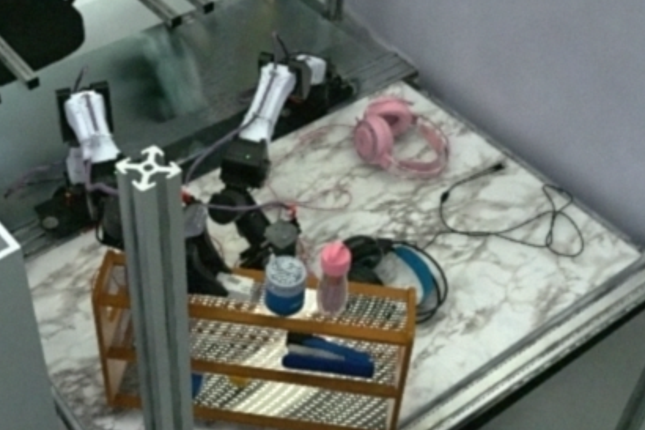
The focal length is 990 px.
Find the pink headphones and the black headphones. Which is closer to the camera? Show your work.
Pink headphones: at (376, 147), depth ≈ 212.0 cm
Black headphones: at (422, 271), depth ≈ 191.3 cm
Depths: 191.3 < 212.0
Closer: black headphones
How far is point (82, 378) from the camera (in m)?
1.78
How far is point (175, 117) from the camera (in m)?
2.30
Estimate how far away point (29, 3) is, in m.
3.17
